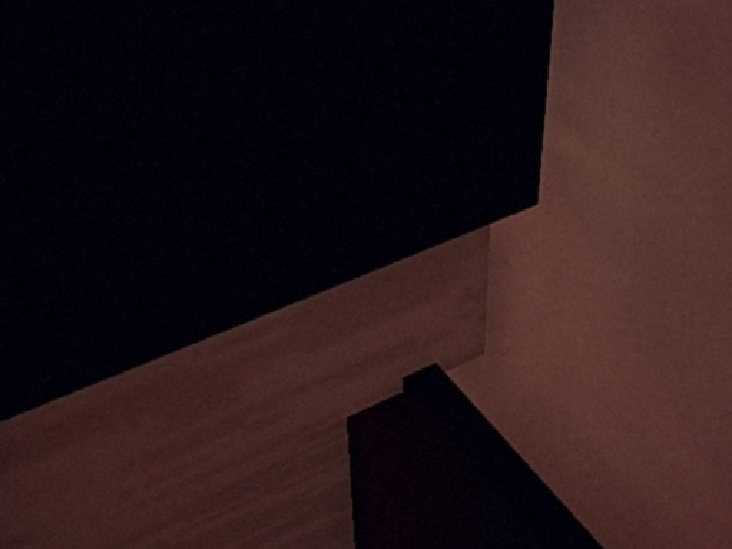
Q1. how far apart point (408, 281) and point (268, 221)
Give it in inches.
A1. 3.4 inches.

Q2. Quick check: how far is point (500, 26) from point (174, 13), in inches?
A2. 2.3 inches.

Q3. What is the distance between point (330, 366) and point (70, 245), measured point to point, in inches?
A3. 4.4 inches.

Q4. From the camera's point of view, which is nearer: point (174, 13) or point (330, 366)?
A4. Point (174, 13).

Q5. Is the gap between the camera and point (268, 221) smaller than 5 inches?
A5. No.

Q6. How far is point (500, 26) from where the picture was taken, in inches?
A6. 7.4 inches.

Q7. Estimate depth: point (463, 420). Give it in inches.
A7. 10.9 inches.

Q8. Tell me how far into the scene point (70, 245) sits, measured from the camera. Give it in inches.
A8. 6.6 inches.

